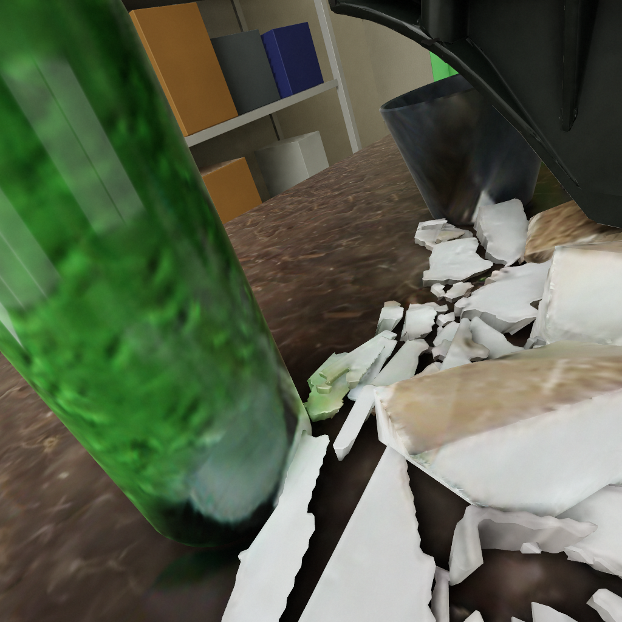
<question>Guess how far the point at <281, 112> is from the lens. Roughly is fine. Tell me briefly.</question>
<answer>Approximately 183 centimeters.</answer>
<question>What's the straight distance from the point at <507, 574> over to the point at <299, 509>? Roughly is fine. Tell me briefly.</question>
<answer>It's about 5 centimeters.</answer>
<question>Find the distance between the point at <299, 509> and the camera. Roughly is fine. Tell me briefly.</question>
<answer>Depth: 10 centimeters.</answer>
